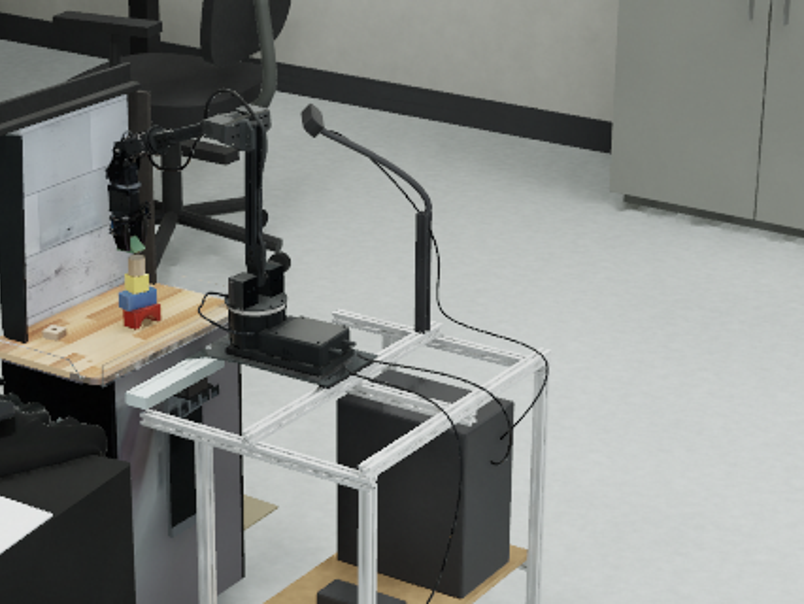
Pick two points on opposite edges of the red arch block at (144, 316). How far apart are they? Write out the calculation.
True size ≈ 6.5 cm
Edges: (122, 321), (160, 314)
Size in pixels = √((160 − 122)² + (321 − 314)²) = 39 px
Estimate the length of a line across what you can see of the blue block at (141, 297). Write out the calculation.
True size ≈ 6.5 cm
Edges: (119, 302), (156, 295)
Size in pixels = √((156 − 119)² + (302 − 295)²) = 38 px
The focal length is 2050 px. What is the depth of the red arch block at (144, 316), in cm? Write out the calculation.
Depth = focal length × true size ÷ size in pixels = 2050 × 6.5 ÷ 39 = 341.7 cm
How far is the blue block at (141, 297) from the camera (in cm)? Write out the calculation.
Depth = focal length × true size ÷ size in pixels = 2050 × 6.5 ÷ 38 = 350.7 cm
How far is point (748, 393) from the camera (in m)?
4.60
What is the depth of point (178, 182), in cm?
529.7
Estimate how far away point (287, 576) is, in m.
3.77
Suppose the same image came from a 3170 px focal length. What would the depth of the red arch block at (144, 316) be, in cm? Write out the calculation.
Depth = focal length × true size ÷ size in pixels = 3170 × 6.5 ÷ 39 = 528.3 cm
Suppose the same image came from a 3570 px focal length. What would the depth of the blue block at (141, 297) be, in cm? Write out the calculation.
Depth = focal length × true size ÷ size in pixels = 3570 × 6.5 ÷ 38 = 610.7 cm
